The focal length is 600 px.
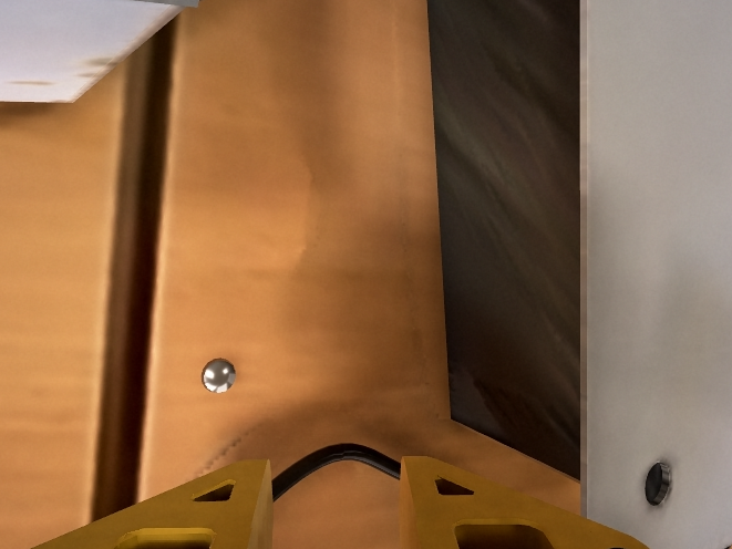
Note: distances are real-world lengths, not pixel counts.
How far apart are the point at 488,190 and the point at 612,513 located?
0.07 meters

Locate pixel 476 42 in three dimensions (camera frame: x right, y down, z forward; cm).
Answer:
(2.6, -5.5, 14.3)

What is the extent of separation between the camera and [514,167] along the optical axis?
0.447 feet

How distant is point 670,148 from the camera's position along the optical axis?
0.358 feet

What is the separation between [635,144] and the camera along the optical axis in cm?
10.4

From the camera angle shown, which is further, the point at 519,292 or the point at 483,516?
the point at 519,292

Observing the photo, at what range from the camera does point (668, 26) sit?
0.11m

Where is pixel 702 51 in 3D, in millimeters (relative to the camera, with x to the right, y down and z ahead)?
(63, -41, 111)

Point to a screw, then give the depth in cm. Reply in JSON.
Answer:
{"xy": [219, 374], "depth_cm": 13.3}

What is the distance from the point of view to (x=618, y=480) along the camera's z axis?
0.359 feet

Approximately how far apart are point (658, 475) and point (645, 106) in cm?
7.1

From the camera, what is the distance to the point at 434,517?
0.241 feet

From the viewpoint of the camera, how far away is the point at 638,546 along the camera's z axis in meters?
0.07

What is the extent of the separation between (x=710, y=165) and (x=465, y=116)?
0.06 m

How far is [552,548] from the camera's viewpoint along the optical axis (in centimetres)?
6.8

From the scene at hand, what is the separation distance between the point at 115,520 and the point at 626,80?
0.10 meters

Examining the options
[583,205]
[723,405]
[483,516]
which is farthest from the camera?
[723,405]

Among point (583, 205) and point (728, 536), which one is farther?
point (728, 536)
